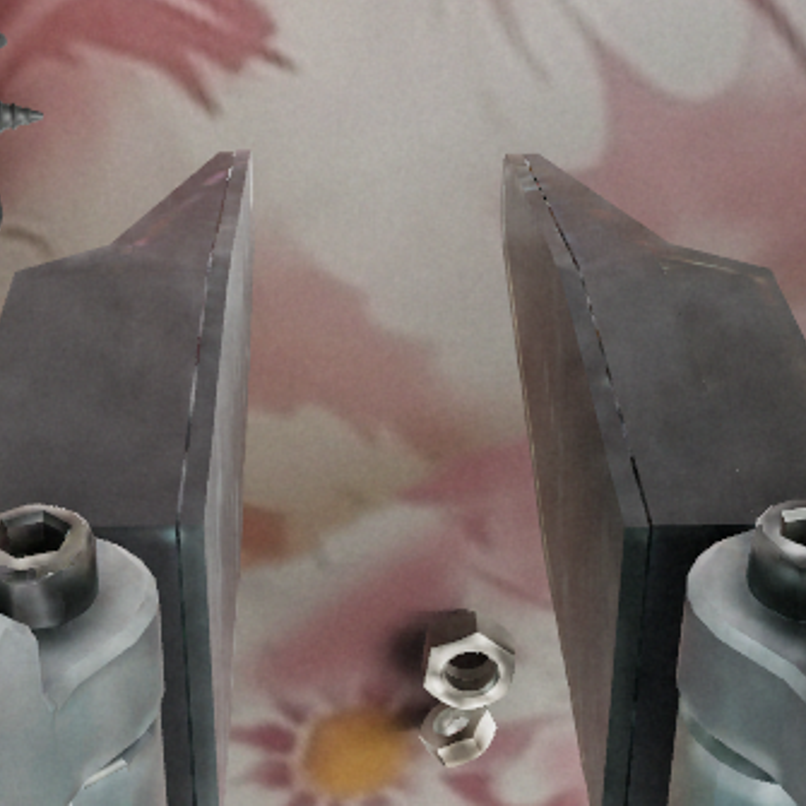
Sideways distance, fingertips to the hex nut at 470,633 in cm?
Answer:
Right by 1.2 centimeters
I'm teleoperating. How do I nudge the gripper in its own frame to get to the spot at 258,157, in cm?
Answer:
Left by 1.1 centimeters, down by 1.7 centimeters and forward by 4.5 centimeters
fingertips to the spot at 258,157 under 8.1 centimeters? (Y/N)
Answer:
Y
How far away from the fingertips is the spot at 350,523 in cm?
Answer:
7.7 centimeters
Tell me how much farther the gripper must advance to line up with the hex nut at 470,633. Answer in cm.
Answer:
3.9 centimeters
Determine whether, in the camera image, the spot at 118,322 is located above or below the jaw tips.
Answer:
Below
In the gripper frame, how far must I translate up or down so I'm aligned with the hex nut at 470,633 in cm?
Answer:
Down by 7.6 centimeters
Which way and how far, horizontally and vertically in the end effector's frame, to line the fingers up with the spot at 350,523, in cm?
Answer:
Left by 0.2 centimeters and down by 6.3 centimeters
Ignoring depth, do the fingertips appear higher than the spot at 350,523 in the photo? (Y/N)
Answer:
Y
